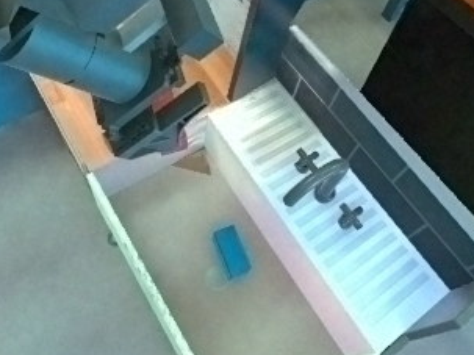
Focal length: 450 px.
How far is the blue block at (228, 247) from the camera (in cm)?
55.4
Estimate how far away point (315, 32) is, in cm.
145.1
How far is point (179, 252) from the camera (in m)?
0.59
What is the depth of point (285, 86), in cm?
63.1
